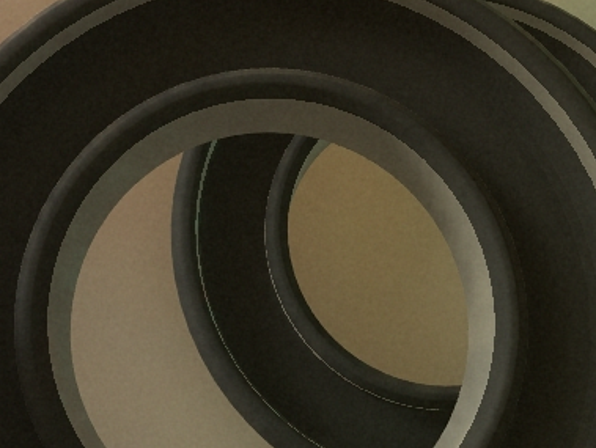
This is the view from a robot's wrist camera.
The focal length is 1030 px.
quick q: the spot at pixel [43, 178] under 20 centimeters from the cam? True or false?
True.
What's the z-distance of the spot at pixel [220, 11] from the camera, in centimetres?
10.5 centimeters.
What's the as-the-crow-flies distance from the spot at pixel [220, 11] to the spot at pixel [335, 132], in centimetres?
1.8 centimeters.
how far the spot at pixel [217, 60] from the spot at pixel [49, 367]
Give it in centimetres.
3.4 centimeters.
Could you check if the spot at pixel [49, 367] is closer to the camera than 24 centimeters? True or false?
True.
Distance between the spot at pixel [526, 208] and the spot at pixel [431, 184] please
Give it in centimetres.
1.0 centimeters.
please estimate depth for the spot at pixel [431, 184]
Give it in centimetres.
10.5 centimeters.
